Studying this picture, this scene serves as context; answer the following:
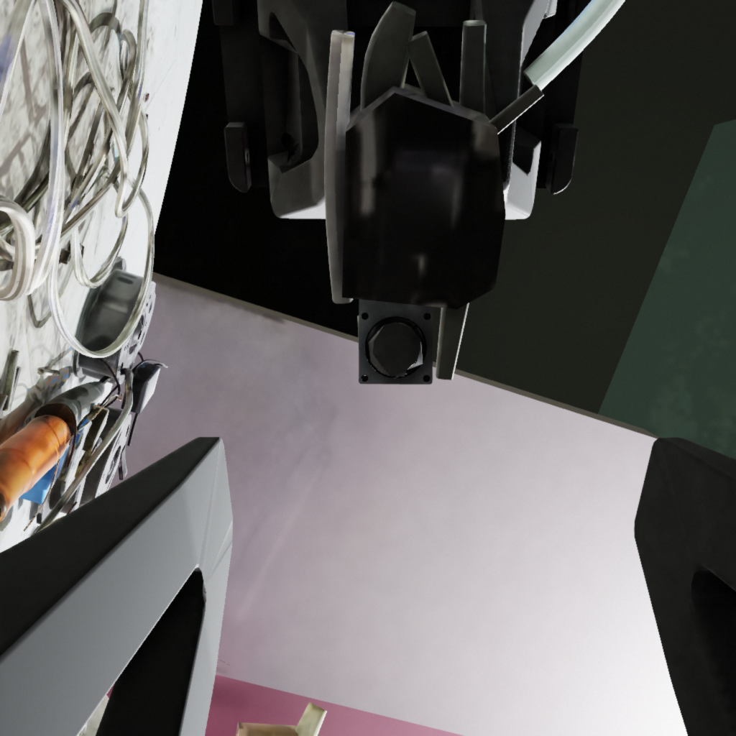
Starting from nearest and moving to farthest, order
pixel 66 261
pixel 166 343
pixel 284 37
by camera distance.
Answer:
pixel 284 37 < pixel 66 261 < pixel 166 343

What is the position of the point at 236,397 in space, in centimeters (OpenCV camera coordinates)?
(-24.4, 5.4, 132.8)

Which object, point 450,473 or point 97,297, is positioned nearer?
point 97,297

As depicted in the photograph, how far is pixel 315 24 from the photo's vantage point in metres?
0.137

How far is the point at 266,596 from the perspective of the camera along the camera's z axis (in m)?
1.404

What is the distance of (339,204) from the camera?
0.400ft

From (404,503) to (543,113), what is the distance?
4.124ft

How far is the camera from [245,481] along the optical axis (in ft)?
4.457

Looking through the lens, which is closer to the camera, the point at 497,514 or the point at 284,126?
the point at 284,126

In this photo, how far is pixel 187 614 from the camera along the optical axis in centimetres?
7.0

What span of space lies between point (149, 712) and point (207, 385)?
50.57 inches

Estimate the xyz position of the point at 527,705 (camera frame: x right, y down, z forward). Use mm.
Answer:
(335, 707, 1506)

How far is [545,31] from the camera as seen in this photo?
0.176 meters

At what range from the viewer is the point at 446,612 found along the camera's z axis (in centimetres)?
144.9

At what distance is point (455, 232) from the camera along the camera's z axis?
118 millimetres

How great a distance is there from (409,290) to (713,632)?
0.233 ft

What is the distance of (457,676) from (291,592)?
0.392m
